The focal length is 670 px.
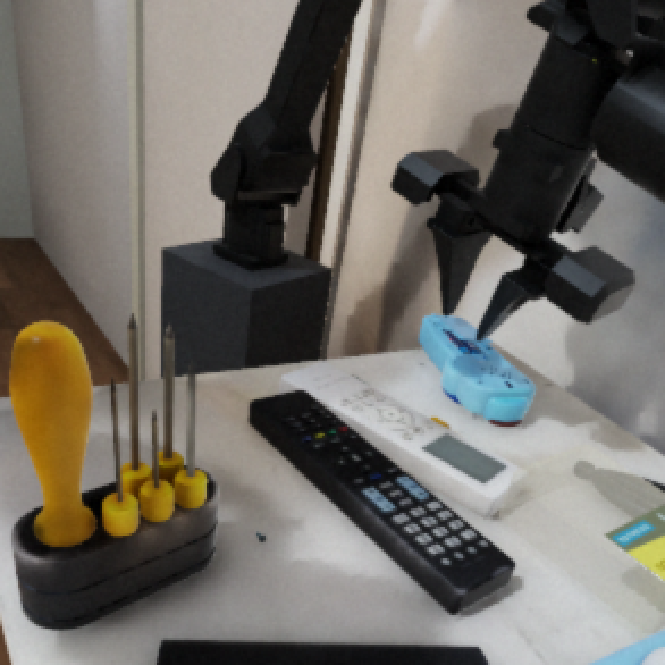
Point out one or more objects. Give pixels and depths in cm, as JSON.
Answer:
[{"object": "black screwdriver holder", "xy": [78, 584], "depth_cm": 28.3}, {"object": "clear plastic case", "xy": [584, 518], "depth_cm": 36.7}, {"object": "small yellow screwdriver", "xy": [137, 477], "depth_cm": 31.1}, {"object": "large yellow screwdriver", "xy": [51, 436], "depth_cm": 25.6}, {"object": "black tv remote", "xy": [439, 534], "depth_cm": 36.0}]

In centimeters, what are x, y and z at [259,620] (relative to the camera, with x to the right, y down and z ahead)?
(-3.6, 14.5, 31.2)

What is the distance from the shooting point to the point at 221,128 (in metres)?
1.200

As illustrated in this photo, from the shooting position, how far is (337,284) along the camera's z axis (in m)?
1.035

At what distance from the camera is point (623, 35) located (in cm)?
37.6

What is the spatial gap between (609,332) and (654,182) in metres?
0.286

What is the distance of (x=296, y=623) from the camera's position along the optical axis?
31.4 cm

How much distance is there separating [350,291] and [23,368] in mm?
778

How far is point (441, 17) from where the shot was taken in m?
0.814

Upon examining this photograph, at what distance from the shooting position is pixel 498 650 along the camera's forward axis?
314 mm

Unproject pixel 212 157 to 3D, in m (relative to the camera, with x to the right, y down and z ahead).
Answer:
(-0.204, -0.286, 1.251)

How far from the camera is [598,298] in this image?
1.404ft

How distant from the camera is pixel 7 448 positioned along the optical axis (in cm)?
41.3
